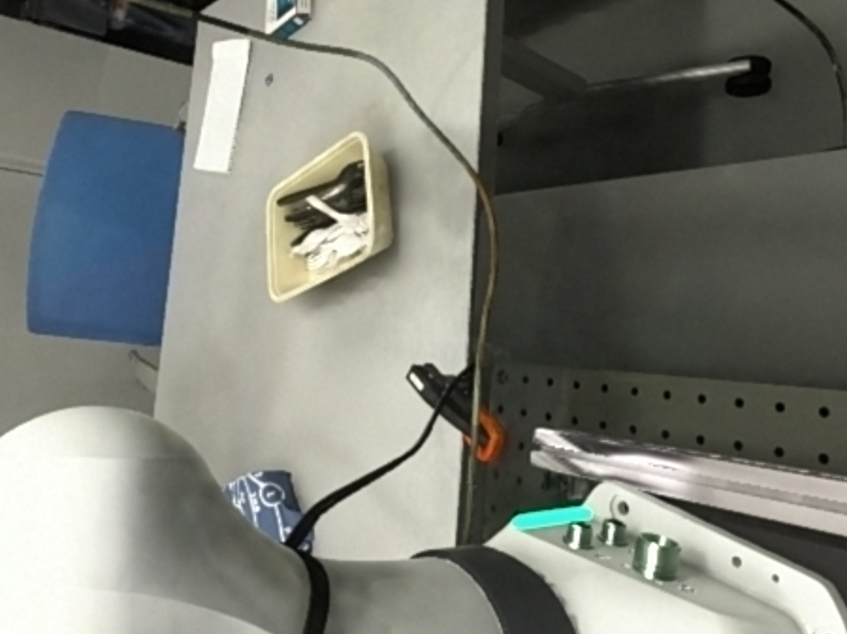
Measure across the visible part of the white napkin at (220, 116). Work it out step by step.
Actual size ~ 21.6 cm
Edges: (211, 171), (233, 39)
Apparent size = sqrt((233 - 211)**2 + (171 - 39)**2) = 134 px
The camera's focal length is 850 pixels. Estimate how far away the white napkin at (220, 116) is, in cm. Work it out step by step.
Depth = focal length * actual size / apparent size = 850 * 21.6 / 134 = 137.0 cm
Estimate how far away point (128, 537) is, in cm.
32.0
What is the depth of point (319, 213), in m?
1.039
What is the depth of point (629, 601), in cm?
43.2
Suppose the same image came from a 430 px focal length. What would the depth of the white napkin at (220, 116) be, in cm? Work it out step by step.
Depth = focal length * actual size / apparent size = 430 * 21.6 / 134 = 69.3 cm
